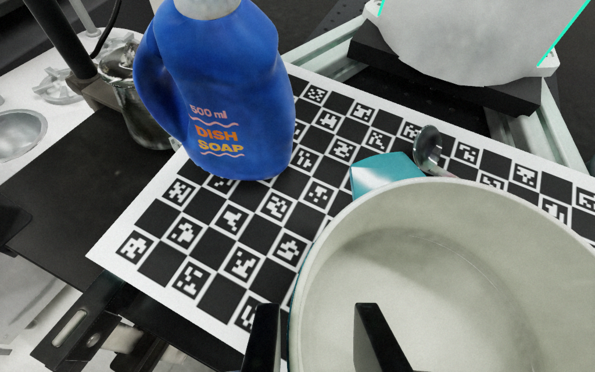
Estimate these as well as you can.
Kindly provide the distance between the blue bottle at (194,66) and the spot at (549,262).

17.0 centimetres

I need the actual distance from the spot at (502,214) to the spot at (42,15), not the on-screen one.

34.7 centimetres

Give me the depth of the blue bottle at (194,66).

10.8 centimetres

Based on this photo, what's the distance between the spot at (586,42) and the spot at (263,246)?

59.6 centimetres

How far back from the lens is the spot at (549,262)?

12.4 centimetres

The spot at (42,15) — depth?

22.9 centimetres

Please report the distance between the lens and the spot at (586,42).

43.8 centimetres

